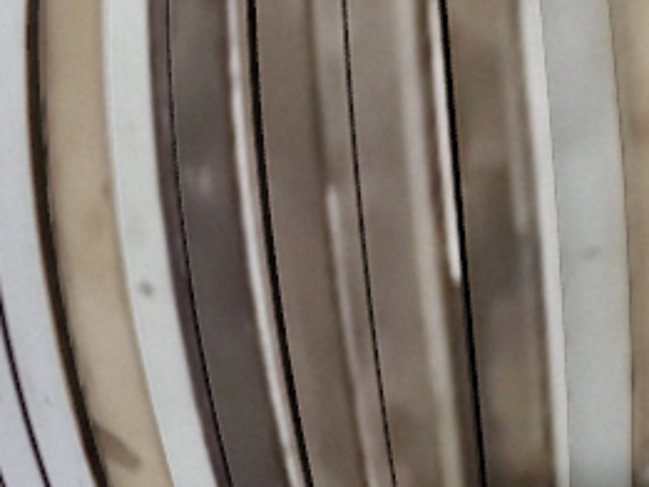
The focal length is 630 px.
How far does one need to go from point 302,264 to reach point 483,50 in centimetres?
6.7

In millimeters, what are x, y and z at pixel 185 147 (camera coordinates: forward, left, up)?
(156, 36, 23)

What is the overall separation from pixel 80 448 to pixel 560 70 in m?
0.18

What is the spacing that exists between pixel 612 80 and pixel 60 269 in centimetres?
16.4

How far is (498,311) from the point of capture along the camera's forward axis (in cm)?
14.5

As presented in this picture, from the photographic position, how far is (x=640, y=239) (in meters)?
0.14

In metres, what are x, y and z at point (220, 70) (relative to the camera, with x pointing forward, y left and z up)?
(0.150, 0.027, 0.041)

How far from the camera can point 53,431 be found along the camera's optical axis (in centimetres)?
19.1

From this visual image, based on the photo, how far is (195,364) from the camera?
170mm

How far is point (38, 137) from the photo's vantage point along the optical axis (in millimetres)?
175

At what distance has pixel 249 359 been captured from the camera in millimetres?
163

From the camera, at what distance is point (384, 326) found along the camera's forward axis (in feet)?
0.50

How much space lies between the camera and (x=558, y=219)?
0.14m

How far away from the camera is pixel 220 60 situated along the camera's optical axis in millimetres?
149

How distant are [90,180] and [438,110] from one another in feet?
0.34

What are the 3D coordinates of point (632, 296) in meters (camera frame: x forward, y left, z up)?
(0.146, -0.077, -0.016)

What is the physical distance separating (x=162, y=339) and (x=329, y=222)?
60 mm
